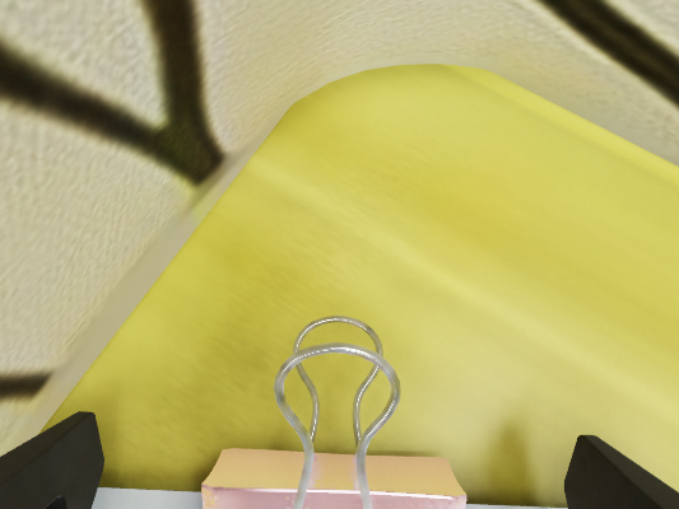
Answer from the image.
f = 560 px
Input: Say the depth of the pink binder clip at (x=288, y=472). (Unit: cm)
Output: 11.3 centimeters or so.
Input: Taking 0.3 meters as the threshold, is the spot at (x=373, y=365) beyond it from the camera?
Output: No
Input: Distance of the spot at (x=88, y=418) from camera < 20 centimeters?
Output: Yes
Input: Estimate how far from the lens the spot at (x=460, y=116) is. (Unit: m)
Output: 0.155 meters or so.
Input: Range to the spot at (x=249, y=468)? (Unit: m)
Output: Roughly 0.115 meters.
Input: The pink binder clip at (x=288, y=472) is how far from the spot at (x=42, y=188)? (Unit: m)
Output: It comes to 0.070 meters.
